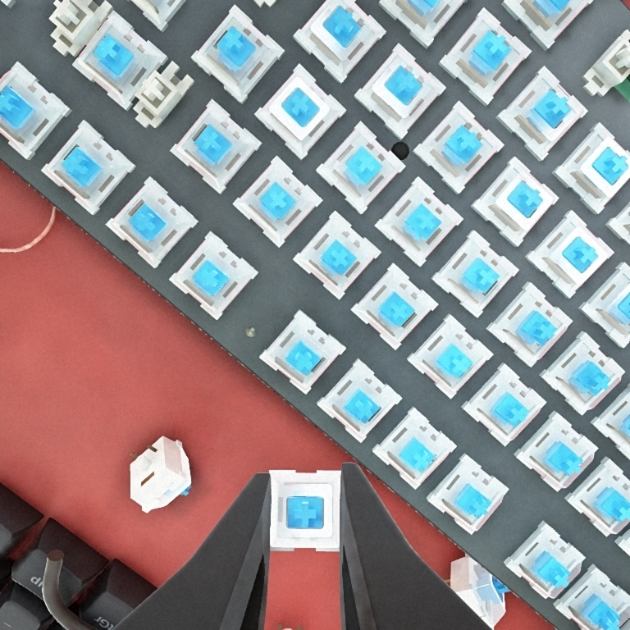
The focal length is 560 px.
The displacement from the fingertips to the usb cable in the end-effector frame is seven centimetres left, six centimetres down and two centimetres forward.
